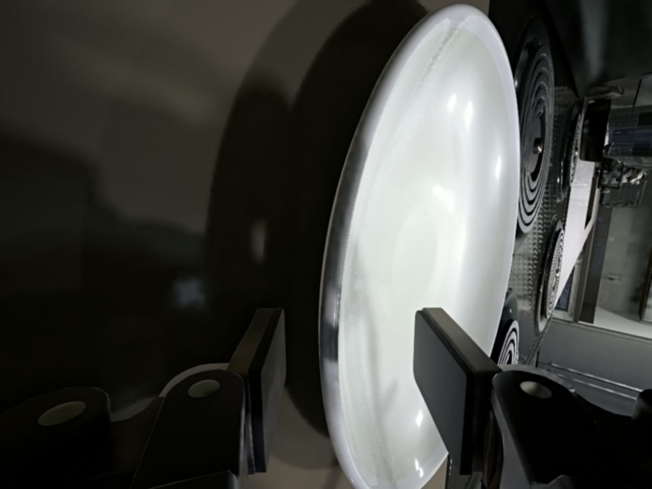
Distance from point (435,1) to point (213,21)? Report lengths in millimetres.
My estimate is 130 millimetres.
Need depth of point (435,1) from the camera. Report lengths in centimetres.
Roughly 16.2 centimetres from the viewpoint.
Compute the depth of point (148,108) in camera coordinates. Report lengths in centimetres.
Roughly 7.1 centimetres.
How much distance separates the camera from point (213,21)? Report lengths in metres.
Looks like 0.079 metres.
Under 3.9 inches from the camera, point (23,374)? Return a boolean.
True
